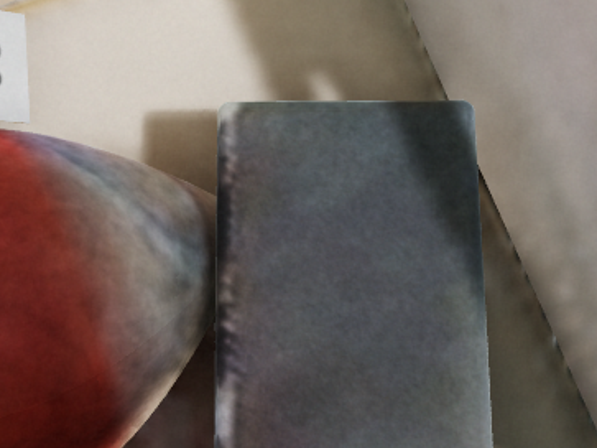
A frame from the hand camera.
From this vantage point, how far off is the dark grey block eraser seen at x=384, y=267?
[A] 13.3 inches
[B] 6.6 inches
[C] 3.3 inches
B
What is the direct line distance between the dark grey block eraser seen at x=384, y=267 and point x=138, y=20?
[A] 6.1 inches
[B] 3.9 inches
B
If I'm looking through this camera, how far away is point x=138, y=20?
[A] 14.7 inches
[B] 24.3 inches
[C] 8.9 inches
C
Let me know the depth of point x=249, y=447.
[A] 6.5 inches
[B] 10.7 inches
A
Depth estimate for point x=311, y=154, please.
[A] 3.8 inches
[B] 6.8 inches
B
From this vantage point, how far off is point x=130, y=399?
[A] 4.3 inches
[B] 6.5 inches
B
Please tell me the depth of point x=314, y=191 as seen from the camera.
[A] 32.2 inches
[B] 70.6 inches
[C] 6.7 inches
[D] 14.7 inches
C
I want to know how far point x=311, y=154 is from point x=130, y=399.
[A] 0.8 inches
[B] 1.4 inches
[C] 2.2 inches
C
